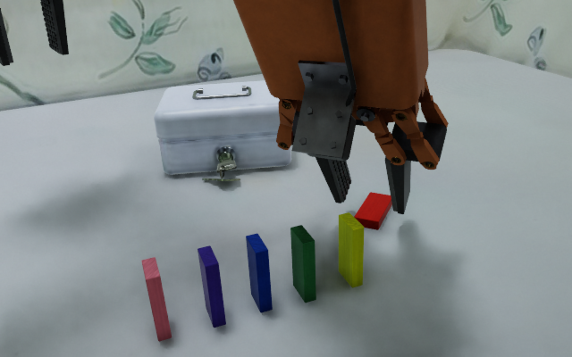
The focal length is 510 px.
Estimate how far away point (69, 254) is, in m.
0.361
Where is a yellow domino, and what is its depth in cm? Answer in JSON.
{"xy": [349, 236], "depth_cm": 30.1}
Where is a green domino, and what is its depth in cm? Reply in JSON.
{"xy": [301, 237], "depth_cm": 28.9}
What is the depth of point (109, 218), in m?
0.406
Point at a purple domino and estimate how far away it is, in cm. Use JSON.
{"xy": [217, 319], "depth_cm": 28.6}
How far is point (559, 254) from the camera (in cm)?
33.5
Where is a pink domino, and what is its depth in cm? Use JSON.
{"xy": [156, 301], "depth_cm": 26.8}
